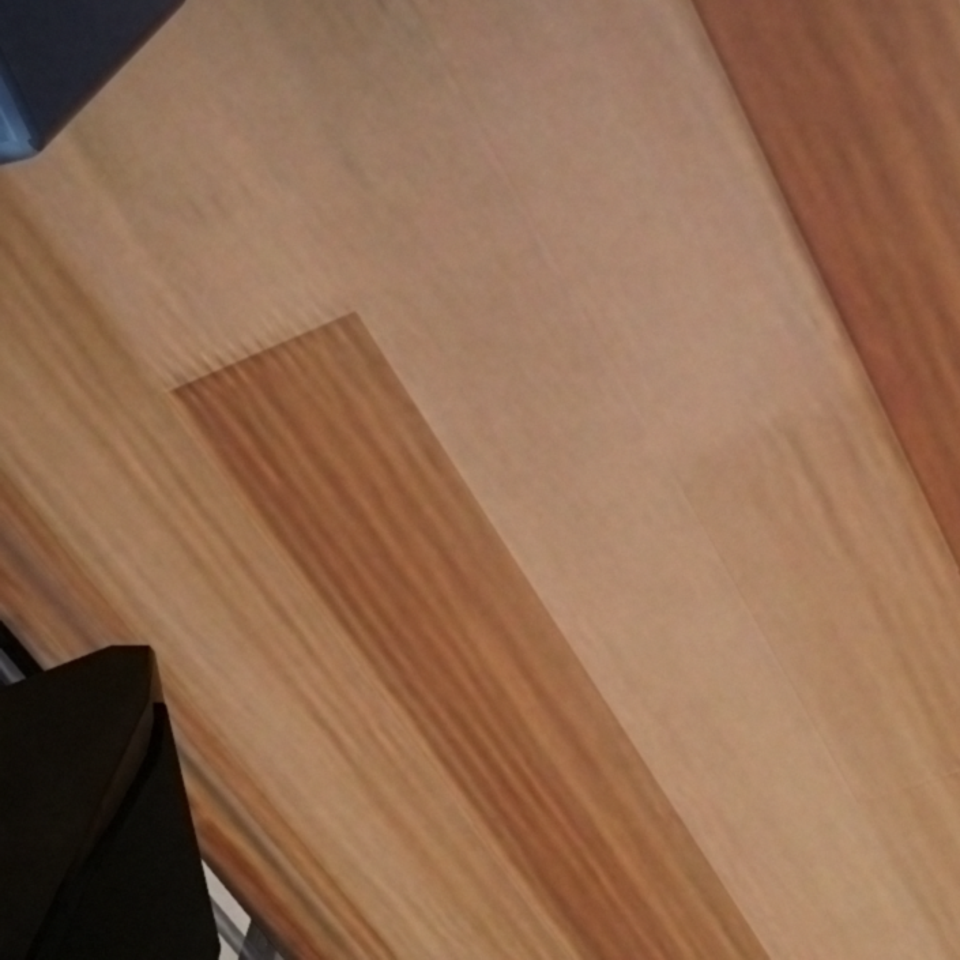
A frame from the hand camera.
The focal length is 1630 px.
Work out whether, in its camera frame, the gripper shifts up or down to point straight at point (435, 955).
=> Down
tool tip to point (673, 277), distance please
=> Roughly 0.122 m
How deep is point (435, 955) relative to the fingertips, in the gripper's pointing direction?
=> Roughly 0.121 m
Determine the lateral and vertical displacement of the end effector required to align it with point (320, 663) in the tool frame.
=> 0.054 m left and 0.089 m down
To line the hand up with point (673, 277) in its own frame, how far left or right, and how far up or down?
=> 0.002 m right and 0.021 m down
